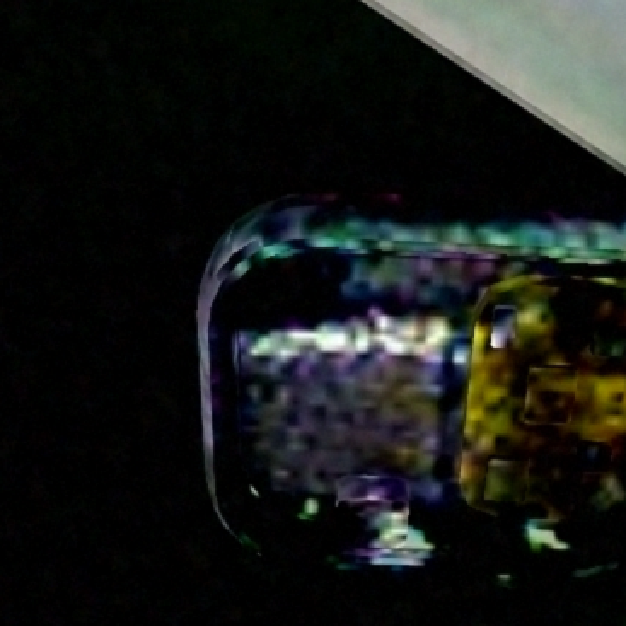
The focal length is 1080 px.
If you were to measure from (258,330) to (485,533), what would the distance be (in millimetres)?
32

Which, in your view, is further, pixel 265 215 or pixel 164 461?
pixel 164 461

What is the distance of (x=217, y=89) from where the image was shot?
9.4 centimetres

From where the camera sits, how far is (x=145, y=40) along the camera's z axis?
9.2 cm

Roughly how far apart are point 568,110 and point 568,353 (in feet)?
0.073

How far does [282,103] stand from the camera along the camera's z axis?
0.309ft

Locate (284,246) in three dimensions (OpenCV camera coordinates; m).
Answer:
(-0.002, -0.005, 0.089)

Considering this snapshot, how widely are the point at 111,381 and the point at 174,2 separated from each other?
0.129 ft

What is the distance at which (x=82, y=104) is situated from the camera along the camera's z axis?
95mm

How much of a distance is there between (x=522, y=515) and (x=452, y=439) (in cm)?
1.1

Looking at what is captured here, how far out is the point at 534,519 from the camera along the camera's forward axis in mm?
108

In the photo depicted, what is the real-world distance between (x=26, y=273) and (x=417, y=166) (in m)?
0.039

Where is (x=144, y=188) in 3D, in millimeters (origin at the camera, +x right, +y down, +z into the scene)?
(-15, -11, 99)

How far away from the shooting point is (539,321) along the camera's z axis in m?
0.094

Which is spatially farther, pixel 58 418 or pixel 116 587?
pixel 116 587

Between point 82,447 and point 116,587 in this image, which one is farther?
point 116,587

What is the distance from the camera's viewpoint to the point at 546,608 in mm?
123

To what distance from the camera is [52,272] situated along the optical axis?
104mm

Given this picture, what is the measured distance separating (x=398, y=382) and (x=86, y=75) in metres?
0.039

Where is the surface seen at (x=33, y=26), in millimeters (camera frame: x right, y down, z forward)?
(-23, -24, 92)

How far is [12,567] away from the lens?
0.093 metres
